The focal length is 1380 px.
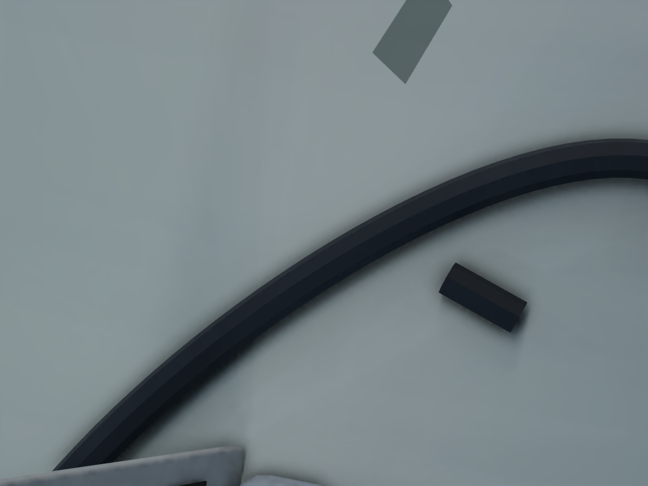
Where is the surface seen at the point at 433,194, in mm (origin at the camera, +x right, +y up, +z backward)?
(25, 11, -314)

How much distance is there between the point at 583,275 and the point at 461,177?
3.7 centimetres

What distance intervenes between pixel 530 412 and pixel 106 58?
132 mm

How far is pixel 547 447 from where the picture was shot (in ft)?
1.05

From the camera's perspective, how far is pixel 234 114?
332mm

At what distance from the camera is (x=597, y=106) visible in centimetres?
32.3

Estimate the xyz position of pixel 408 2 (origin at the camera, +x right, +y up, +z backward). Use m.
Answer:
(0.020, 0.057, -0.329)

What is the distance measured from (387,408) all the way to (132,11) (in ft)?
0.37

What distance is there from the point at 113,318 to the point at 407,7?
4.03 inches

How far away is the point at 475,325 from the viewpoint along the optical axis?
323mm

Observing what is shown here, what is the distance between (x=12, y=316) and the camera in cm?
33.3

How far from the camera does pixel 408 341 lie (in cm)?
32.4

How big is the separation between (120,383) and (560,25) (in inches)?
5.30

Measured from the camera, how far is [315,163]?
12.95 inches

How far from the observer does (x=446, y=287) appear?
31.6 cm

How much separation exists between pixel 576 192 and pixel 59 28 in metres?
0.13

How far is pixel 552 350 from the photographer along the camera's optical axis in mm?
321

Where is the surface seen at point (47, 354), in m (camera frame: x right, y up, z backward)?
(-0.067, -0.027, -0.332)
